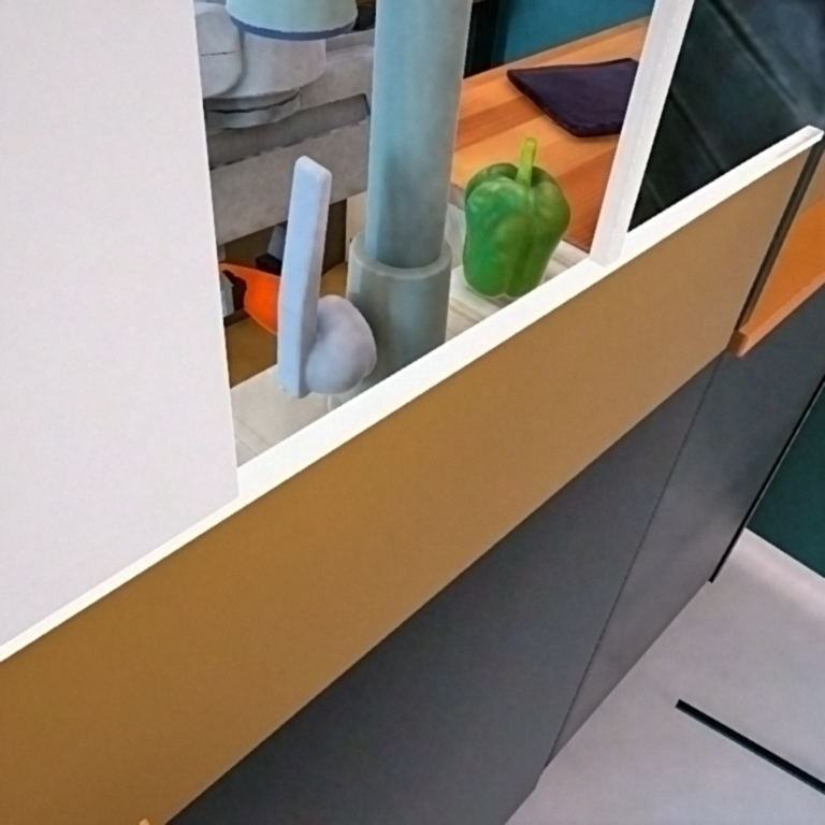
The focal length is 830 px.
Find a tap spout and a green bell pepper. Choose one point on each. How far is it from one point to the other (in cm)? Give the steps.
Tap spout: at (408, 229), depth ≈ 26.8 cm
Green bell pepper: at (507, 199), depth ≈ 35.7 cm
Gap across the image ≈ 5.3 cm
Depth gap = 35.7 - 26.8 = 8.9 cm
Distance = √(gap across the image² + depth gap²) = √(5.3² + 8.9²) = 10.4 cm
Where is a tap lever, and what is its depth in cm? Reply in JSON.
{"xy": [342, 352], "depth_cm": 27.0}
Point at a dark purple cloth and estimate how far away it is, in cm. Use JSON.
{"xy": [605, 104], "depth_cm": 56.4}
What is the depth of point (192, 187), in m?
0.118
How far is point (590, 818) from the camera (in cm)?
74.3
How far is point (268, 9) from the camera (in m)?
0.280
